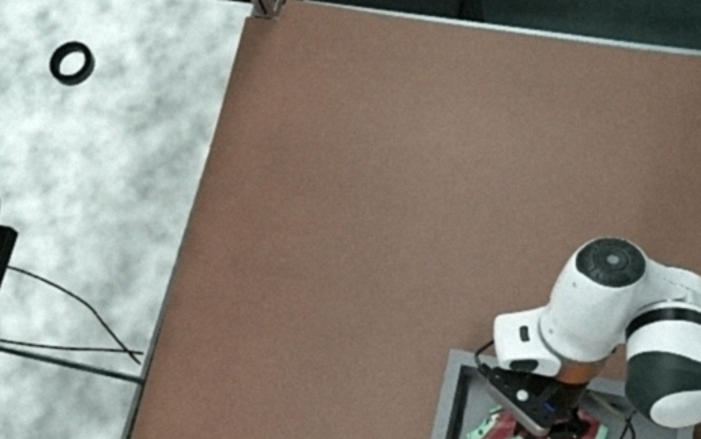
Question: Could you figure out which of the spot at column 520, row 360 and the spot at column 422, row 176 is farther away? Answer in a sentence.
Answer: From the camera's viewpoint, the farther of the spot at column 520, row 360 and the spot at column 422, row 176 is the spot at column 422, row 176.

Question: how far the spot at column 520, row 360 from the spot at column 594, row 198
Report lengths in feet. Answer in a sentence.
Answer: Going straight from the spot at column 520, row 360 to the spot at column 594, row 198 covers 2.4 feet.

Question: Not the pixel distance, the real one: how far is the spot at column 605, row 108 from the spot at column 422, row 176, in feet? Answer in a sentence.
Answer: Between the spot at column 605, row 108 and the spot at column 422, row 176, the distance is 1.1 feet.

